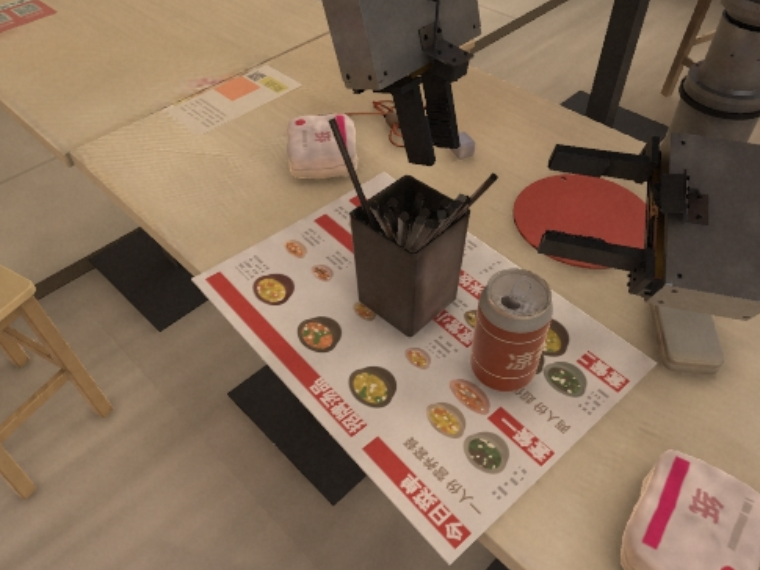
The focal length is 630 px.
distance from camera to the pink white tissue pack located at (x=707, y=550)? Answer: The pink white tissue pack located at (x=707, y=550) sits about 18.4 inches away.
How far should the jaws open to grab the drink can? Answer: About 2.5 inches across.
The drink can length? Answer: 4.8 inches, roughly.
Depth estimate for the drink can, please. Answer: I'd estimate 21.3 inches.
